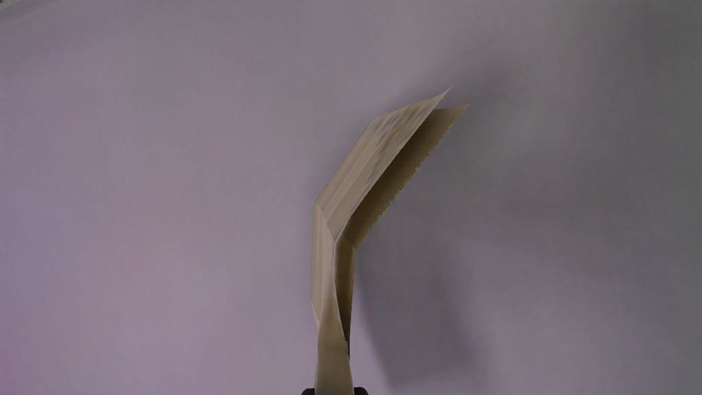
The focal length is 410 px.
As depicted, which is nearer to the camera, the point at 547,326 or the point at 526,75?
the point at 526,75

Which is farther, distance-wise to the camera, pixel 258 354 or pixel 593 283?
pixel 258 354

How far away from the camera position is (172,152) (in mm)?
225

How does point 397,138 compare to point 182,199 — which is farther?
point 182,199

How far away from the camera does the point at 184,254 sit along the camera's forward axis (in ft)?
0.775

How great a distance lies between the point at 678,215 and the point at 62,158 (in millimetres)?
330

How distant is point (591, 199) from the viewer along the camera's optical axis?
20.4cm

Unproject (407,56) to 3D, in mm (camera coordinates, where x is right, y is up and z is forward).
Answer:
(28, 69, 200)

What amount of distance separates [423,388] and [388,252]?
85mm

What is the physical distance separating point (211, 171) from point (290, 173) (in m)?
0.045

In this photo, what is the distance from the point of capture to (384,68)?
0.203 meters

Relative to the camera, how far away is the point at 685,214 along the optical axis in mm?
200

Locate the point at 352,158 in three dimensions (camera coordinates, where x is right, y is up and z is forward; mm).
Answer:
(1, 16, 161)

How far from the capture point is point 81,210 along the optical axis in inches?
9.38

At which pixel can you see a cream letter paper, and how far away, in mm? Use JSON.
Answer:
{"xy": [368, 166], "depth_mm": 119}

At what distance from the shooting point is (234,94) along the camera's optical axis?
214mm

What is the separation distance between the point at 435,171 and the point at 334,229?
11.6 cm

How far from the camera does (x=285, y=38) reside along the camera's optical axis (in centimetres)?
20.5
